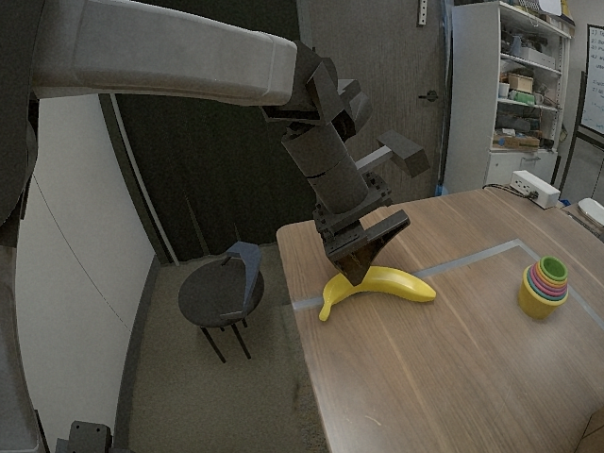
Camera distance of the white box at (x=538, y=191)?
approx. 20.1 inches
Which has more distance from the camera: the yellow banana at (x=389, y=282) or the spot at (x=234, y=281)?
the spot at (x=234, y=281)
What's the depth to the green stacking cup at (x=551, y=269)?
approx. 11.2 inches
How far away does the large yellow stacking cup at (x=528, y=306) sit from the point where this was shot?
approx. 11.4 inches
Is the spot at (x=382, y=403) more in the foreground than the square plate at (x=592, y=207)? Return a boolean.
true
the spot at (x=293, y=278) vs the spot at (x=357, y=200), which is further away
the spot at (x=293, y=278)
